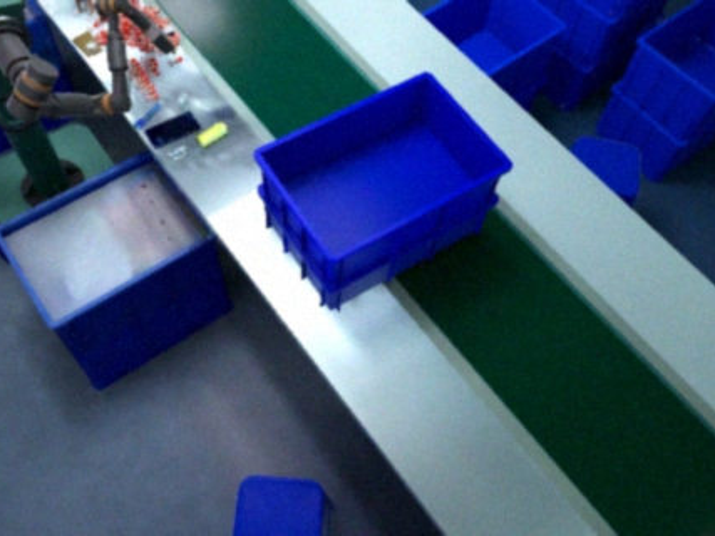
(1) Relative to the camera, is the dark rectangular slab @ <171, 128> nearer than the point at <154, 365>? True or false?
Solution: True.
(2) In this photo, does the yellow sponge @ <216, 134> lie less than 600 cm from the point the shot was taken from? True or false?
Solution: True.
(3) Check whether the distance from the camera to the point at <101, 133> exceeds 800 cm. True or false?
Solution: False.
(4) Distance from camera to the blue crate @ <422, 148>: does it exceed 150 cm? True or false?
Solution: True.
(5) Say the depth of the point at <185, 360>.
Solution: 287 cm.
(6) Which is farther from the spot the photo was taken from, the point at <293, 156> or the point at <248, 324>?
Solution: The point at <248, 324>.
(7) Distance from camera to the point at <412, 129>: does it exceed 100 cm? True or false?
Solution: True.
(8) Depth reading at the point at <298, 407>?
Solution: 281 cm.
